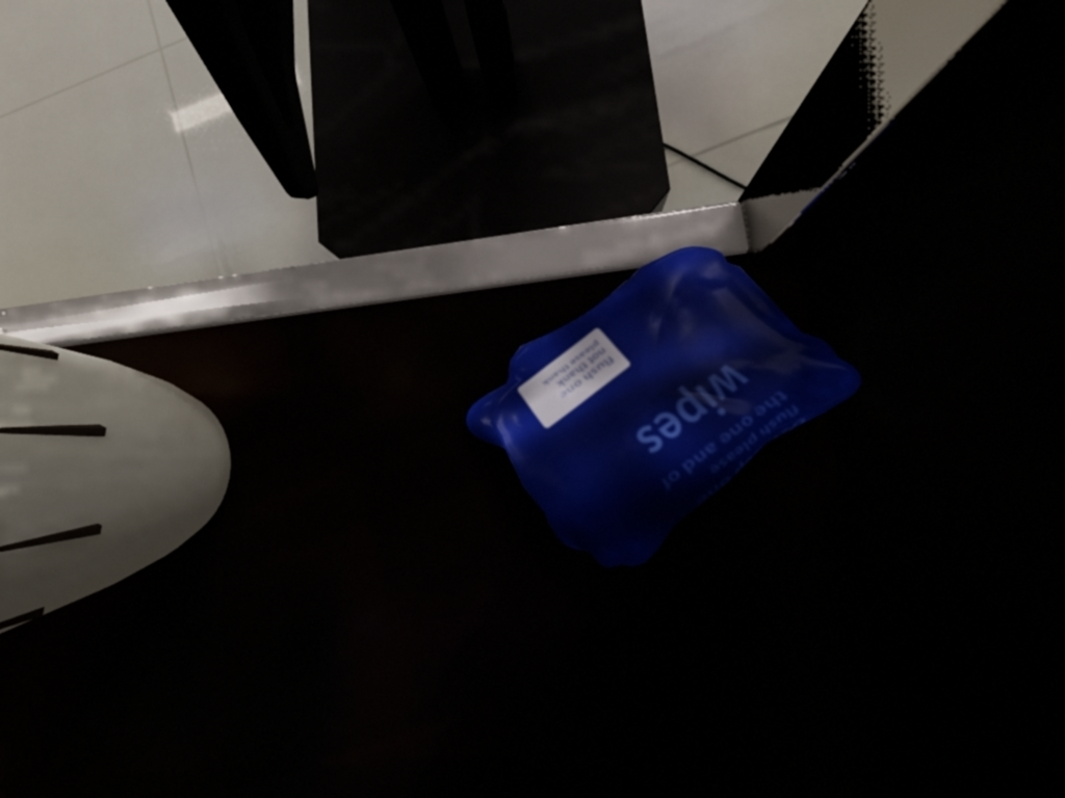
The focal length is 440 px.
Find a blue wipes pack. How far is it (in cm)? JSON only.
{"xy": [698, 403], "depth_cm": 13.2}
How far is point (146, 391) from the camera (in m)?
0.13
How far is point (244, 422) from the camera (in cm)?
16.8
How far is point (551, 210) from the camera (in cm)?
73.2
